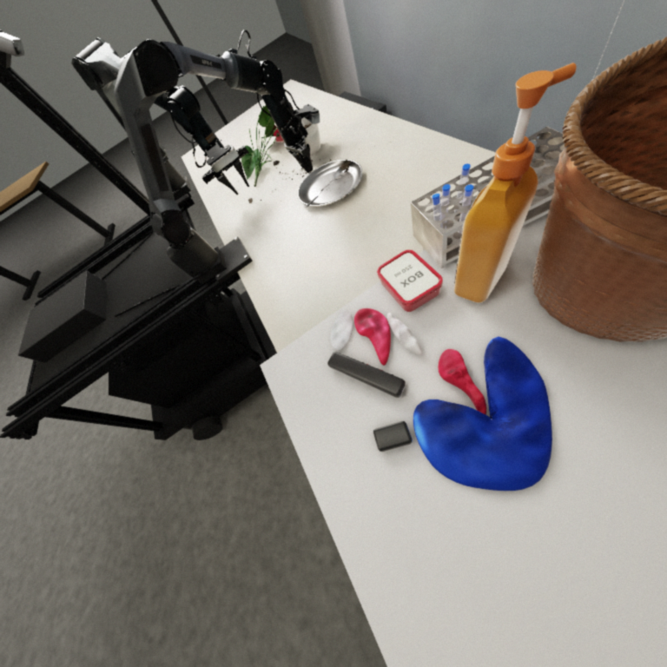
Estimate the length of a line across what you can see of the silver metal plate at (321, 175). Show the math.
Physical size ≈ 20.2 cm
Opposite edges: (298, 198), (361, 167)
Size in pixels = √((361 − 298)² + (198 − 167)²) = 70 px
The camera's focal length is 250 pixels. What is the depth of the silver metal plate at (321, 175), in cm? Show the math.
Distance = focal length × physical size / size in pixels = 250 × 20.2 / 70 = 72.1 cm
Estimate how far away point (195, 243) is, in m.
0.64
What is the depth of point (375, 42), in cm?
113.8
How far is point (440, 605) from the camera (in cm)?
29.3
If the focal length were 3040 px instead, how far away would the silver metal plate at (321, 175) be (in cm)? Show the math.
Distance = focal length × physical size / size in pixels = 3040 × 20.2 / 70 = 877.3 cm
